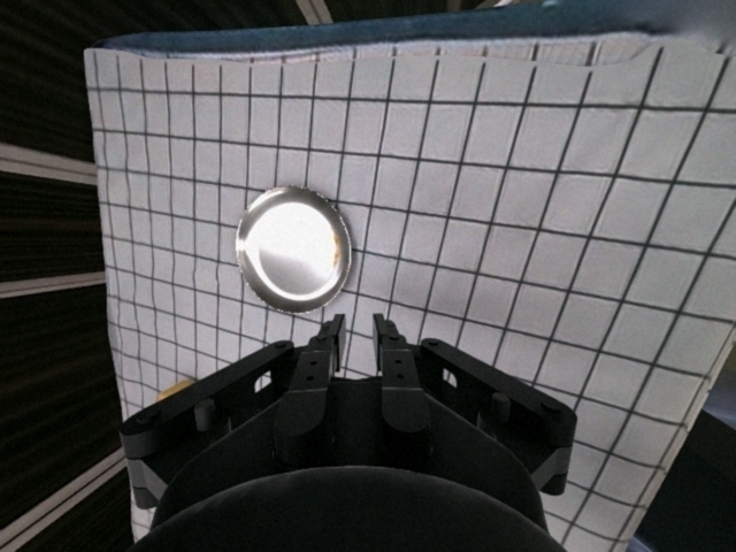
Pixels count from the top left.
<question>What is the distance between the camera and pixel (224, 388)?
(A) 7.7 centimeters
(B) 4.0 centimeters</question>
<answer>(A)</answer>
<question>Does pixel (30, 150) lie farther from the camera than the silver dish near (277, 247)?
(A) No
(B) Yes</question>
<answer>(B)</answer>
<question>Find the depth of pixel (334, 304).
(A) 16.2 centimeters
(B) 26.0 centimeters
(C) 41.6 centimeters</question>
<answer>(B)</answer>
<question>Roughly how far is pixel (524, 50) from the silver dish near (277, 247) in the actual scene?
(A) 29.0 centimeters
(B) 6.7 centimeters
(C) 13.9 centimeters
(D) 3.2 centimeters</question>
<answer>(A)</answer>
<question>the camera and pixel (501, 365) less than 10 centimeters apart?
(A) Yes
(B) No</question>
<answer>(B)</answer>
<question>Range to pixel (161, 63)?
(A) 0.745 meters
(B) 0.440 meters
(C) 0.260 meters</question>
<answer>(C)</answer>
